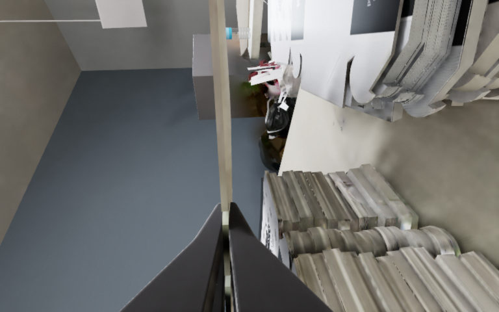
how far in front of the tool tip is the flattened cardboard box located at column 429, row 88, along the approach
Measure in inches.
2.5 inches
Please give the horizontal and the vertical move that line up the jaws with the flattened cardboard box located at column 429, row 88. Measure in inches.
4.9 inches right, 1.4 inches up
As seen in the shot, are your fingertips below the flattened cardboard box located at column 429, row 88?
yes
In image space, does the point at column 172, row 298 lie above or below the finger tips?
below
